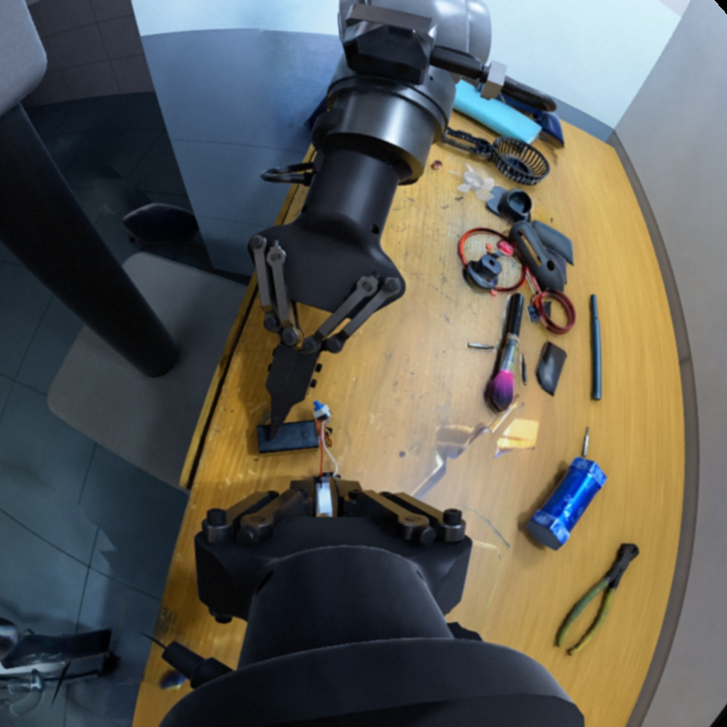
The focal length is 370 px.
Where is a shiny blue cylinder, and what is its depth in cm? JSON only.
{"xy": [567, 494], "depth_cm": 22.0}
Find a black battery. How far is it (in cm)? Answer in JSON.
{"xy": [295, 436], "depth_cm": 23.6}
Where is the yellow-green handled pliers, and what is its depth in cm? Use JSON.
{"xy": [629, 551], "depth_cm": 21.4}
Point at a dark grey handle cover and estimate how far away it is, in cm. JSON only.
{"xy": [557, 282], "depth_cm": 30.2}
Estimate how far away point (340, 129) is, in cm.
16.7
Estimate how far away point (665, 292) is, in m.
0.327
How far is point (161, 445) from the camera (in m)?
0.846
